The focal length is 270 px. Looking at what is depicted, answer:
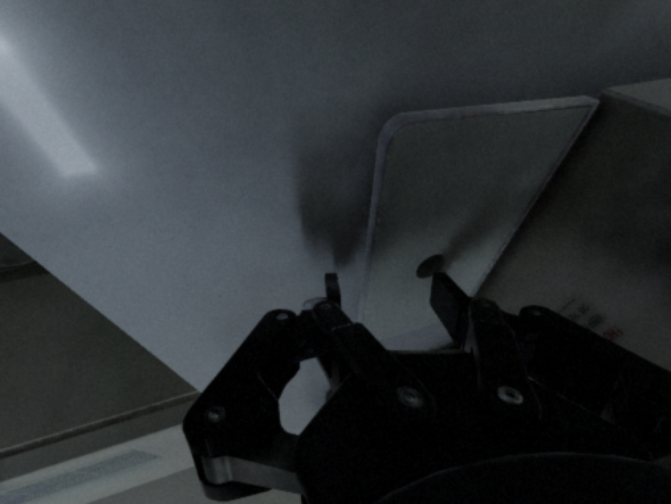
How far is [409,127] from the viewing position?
9.9cm

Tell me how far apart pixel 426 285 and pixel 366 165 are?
0.09m

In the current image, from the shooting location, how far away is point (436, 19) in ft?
0.33

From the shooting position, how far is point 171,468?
851 mm

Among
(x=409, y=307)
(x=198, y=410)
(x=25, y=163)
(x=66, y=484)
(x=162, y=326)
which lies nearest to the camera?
(x=198, y=410)

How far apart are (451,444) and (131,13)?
136mm

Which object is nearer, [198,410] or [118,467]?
[198,410]

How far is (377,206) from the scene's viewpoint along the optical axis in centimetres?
12.1

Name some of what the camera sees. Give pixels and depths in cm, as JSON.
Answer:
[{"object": "thin rectangular plate", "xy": [456, 113], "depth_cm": 10.3}]

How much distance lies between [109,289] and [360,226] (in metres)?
0.13

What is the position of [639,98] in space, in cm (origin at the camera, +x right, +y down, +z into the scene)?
(11.6, -5.8, 11.0)

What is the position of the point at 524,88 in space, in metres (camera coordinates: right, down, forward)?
(0.086, -0.074, 0.131)

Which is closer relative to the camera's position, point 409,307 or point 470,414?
point 470,414

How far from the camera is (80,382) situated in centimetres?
67.7

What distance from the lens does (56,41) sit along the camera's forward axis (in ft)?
0.24

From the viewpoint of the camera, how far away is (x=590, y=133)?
12.6 centimetres

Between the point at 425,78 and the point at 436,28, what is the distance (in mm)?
15

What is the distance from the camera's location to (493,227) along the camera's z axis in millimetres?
159
